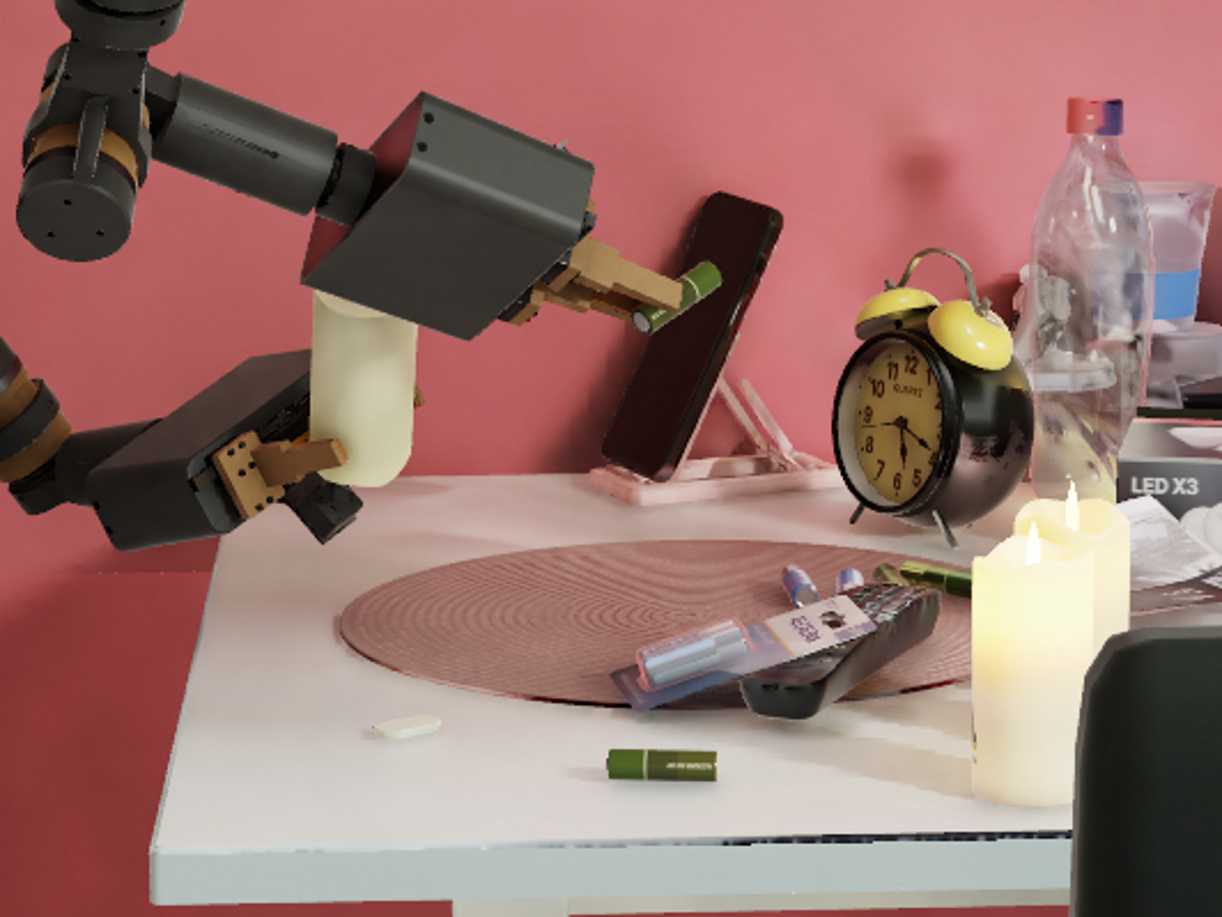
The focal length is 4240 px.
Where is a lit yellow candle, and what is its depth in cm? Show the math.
Position in the image: (1014, 741)
Opposite edges: (1032, 524), (1032, 806)
Span in the image = 806 - 524 = 282 px
Physical span ~ 12.3 cm
Distance from the camera = focal length * physical span / span in the image = 4240 * 12.3 / 282 = 184.9 cm
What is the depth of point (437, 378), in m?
2.608
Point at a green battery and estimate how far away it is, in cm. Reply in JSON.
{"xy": [704, 283], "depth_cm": 200.7}
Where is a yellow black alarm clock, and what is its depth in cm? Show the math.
Position in the image: (968, 451)
Opposite edges: (906, 523), (971, 278)
Span in the image = sqrt((971 - 906)**2 + (523 - 278)**2) = 253 px
Physical span ~ 14.3 cm
Distance from the camera = focal length * physical span / span in the image = 4240 * 14.3 / 253 = 239.7 cm
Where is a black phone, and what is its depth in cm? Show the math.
Position in the image: (651, 433)
Opposite edges: (633, 473), (750, 200)
Span in the image = sqrt((750 - 633)**2 + (473 - 200)**2) = 297 px
Physical span ~ 17.8 cm
Distance from the camera = focal length * physical span / span in the image = 4240 * 17.8 / 297 = 254.1 cm
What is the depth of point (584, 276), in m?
1.969
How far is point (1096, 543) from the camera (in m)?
1.919
